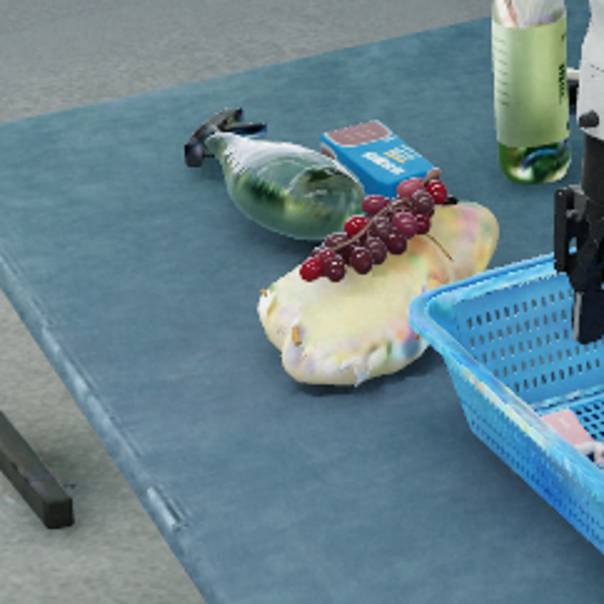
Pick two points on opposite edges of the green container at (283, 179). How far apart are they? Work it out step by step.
Actual span ≈ 7.5 cm
Edge pixels: (267, 229), (295, 144)
Span in the image = √((295 - 267)² + (229 - 144)²) = 89 px
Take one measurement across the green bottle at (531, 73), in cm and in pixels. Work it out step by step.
Actual span ≈ 5.9 cm
Edge pixels: (494, 75), (566, 72)
Span in the image = √((566 - 494)² + (75 - 72)²) = 72 px
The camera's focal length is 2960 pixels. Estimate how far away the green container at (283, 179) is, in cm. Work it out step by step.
Depth = focal length × actual span / span in the image = 2960 × 7.5 / 89 = 249.4 cm
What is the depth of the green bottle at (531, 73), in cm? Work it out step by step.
Depth = focal length × actual span / span in the image = 2960 × 5.9 / 72 = 242.6 cm
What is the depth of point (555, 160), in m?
2.498
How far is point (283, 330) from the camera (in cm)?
225.3
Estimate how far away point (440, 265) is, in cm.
226.1
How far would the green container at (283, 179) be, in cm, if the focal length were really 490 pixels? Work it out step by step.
Depth = focal length × actual span / span in the image = 490 × 7.5 / 89 = 41.3 cm
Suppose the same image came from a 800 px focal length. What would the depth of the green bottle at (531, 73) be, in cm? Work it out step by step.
Depth = focal length × actual span / span in the image = 800 × 5.9 / 72 = 65.6 cm
